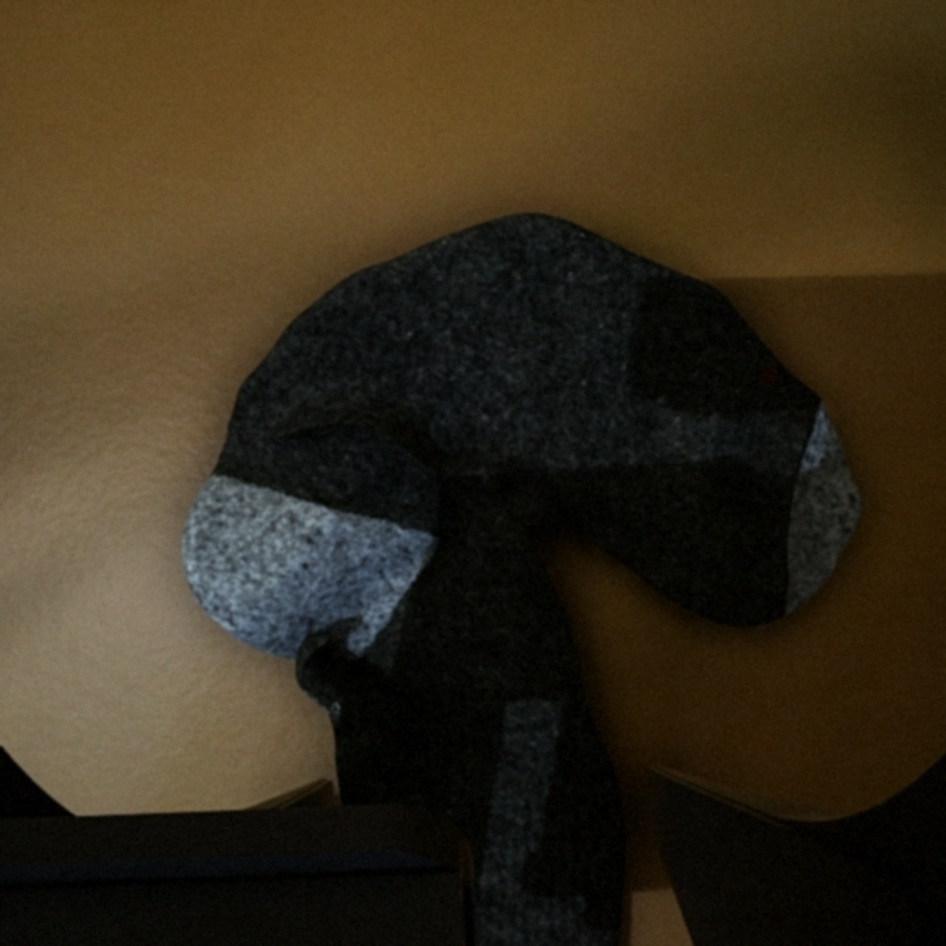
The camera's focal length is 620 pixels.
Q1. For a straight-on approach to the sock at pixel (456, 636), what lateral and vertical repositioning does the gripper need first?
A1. 8 millimetres to the left and 37 millimetres up

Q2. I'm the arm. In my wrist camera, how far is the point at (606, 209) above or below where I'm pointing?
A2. 127 millimetres up

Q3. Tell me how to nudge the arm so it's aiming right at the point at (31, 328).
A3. 112 millimetres to the left and 100 millimetres up

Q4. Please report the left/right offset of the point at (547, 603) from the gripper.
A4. 13 millimetres to the right

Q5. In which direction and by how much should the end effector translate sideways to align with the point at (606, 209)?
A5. 30 millimetres to the right

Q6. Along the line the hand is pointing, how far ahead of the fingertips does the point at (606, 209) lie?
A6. 61 millimetres

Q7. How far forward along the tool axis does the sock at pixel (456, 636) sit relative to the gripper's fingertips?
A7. 10 millimetres

